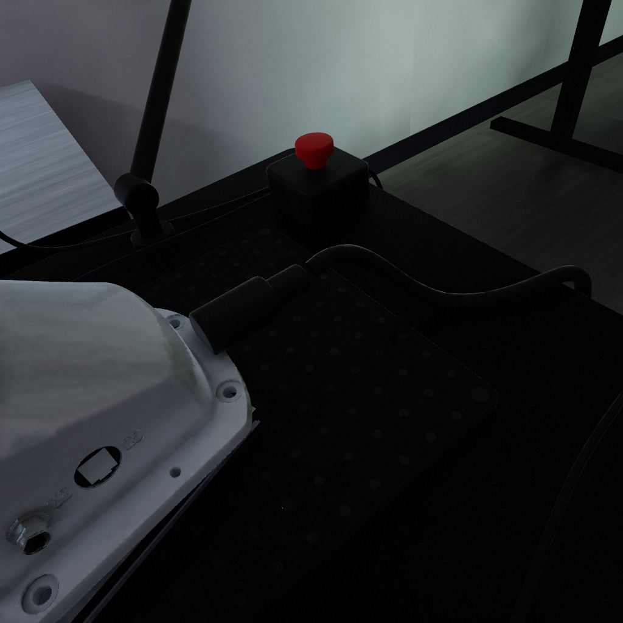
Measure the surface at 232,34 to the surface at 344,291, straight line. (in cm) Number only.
127.2
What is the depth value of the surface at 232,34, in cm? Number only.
139.7
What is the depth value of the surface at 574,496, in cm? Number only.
30.0
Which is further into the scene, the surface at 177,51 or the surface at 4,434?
surface at 177,51
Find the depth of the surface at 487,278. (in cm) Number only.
44.6
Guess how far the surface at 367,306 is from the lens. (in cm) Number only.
41.6
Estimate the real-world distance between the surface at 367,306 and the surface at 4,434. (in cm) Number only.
28.5
